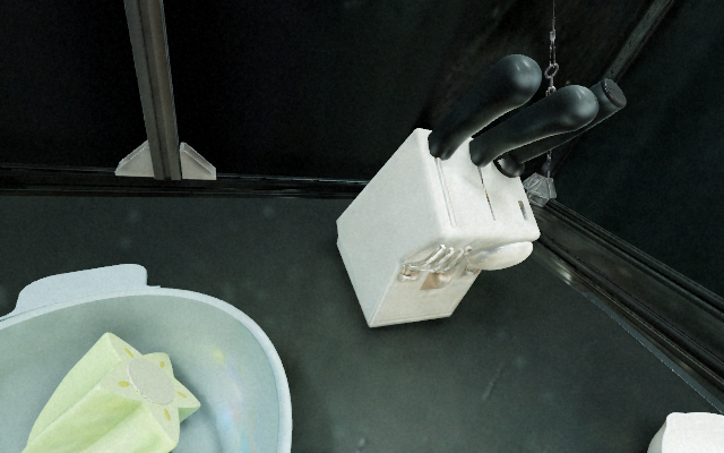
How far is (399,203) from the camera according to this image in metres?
0.159

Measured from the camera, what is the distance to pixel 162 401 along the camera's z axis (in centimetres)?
10.3

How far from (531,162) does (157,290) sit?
580 millimetres

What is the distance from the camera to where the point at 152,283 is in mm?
183

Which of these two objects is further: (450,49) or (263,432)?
(450,49)

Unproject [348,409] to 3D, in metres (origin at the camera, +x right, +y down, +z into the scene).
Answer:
(-0.007, 0.101, 0.152)

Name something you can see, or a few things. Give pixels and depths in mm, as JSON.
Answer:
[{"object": "toy kitchen knife", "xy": [516, 129], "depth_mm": 128}]

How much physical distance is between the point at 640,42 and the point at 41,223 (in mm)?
717

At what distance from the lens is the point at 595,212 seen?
1.591 ft

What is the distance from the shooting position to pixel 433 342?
0.203 meters

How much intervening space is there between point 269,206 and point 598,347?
1.111 ft

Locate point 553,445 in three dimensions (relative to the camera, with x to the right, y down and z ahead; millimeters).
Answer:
(114, 131, 164)

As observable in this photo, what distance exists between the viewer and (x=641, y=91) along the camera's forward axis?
1.363ft

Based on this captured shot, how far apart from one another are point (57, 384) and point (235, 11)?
26.4cm

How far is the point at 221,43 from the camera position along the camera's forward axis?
231mm

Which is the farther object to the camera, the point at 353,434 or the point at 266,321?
the point at 266,321

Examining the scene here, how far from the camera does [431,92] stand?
0.339 m

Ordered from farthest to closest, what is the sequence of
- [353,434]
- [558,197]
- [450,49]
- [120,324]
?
[558,197] → [450,49] → [353,434] → [120,324]
